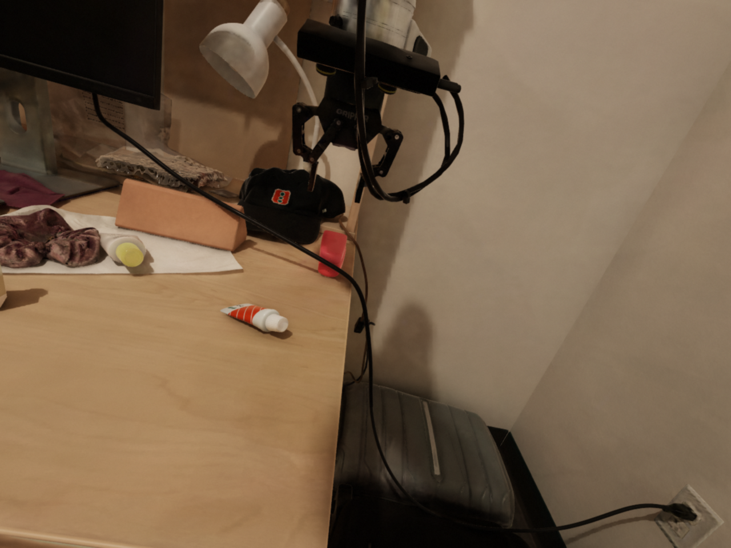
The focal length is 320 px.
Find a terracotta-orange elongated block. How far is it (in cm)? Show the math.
Pixel: (200, 222)
Opposite edges: (178, 239), (188, 193)
Span in the image = √((188 - 178)² + (239 - 193)²) = 47 px
Real span ≈ 6.8 cm
Depth = focal length × real span / span in the image = 320 × 6.8 / 47 = 46.3 cm
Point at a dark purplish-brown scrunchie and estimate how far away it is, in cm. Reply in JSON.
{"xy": [65, 241], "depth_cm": 34.9}
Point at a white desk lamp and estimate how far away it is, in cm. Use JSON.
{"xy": [231, 46], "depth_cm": 55.2}
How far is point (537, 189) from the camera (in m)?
0.876
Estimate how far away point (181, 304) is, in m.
0.339
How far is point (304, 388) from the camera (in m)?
0.277
